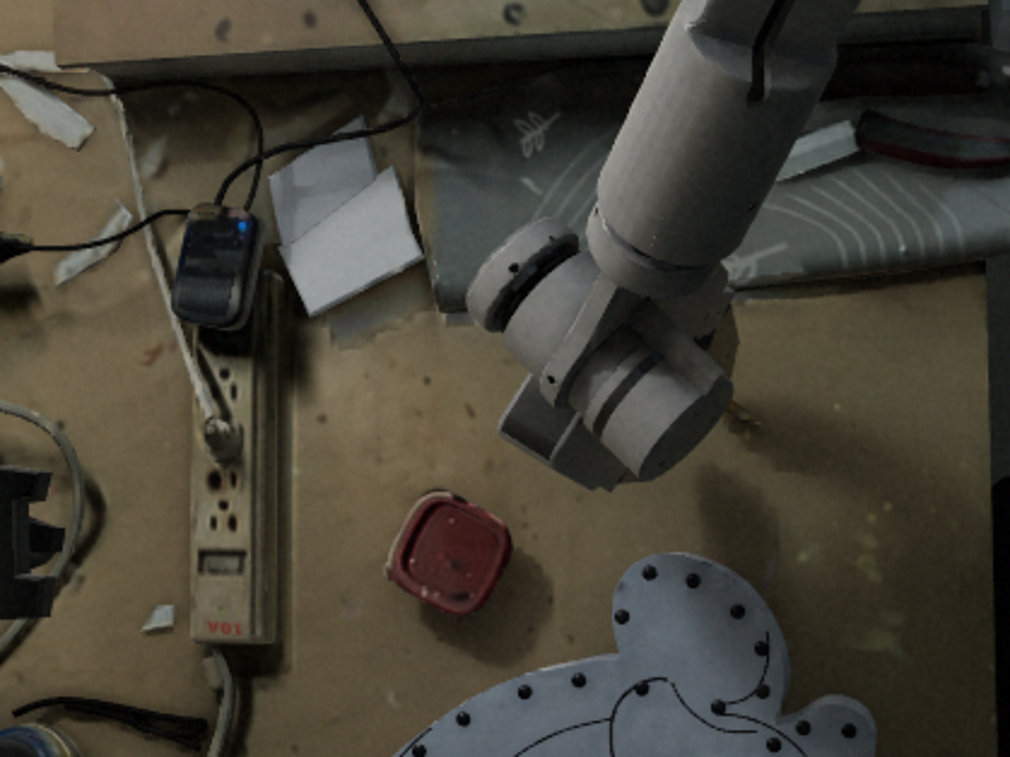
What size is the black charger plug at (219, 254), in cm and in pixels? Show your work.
Real span ≈ 8.0 cm
Edge pixels: (206, 325), (229, 207)
Apparent span = √((229 − 206)² + (325 − 207)²) = 120 px
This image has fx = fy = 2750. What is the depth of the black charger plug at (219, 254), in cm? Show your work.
Depth = focal length × real span / apparent span = 2750 × 8.0 / 120 = 183.3 cm
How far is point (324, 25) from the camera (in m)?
1.767
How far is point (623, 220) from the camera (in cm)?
125.1
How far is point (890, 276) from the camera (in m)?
1.842
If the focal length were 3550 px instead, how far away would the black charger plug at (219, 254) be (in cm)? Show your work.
Depth = focal length × real span / apparent span = 3550 × 8.0 / 120 = 236.7 cm
